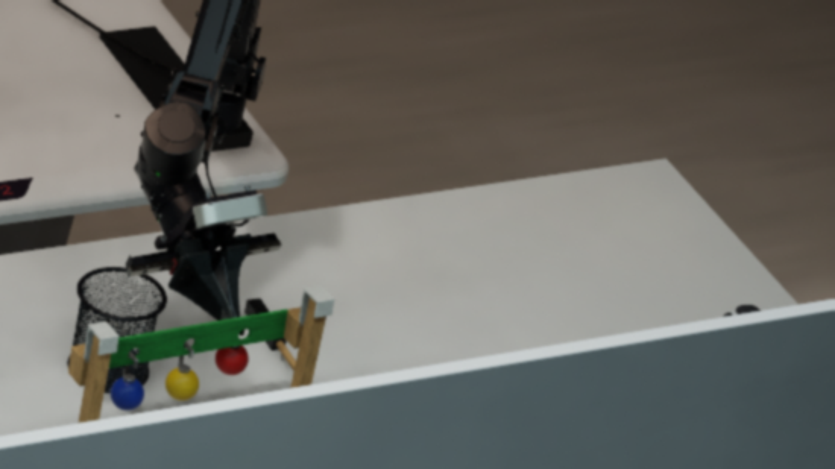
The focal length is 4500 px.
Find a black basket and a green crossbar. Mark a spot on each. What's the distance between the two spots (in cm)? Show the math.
Black basket: at (149, 316), depth ≈ 453.3 cm
Green crossbar: at (223, 336), depth ≈ 446.2 cm
Gap across the image ≈ 7.9 cm
Depth gap = 453.3 - 446.2 = 7.1 cm
Distance = sqrt(gap across the image^2 + depth gap^2) = sqrt(7.9^2 + 7.1^2) = 10.6 cm
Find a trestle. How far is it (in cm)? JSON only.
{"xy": [313, 331], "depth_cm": 445.9}
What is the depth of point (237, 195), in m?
4.449
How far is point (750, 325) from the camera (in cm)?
426.2
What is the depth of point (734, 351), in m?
4.274
